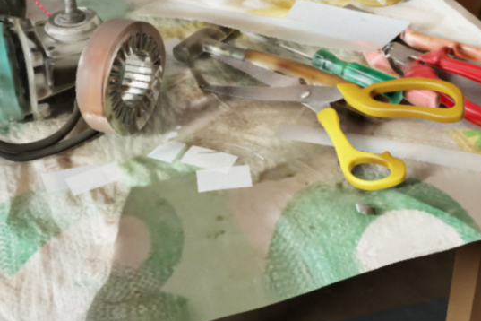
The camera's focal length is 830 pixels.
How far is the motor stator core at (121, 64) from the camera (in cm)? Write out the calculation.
Actual span ~ 8.9 cm
Endpoints: (108, 132), (130, 19)
Span in the image = sqrt((130 - 108)**2 + (132 - 19)**2) = 115 px
Distance from the camera = focal length * actual span / span in the image = 830 * 8.9 / 115 = 64.2 cm
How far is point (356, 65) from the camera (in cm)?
71.7
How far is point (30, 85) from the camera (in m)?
0.668
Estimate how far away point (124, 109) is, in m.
0.650
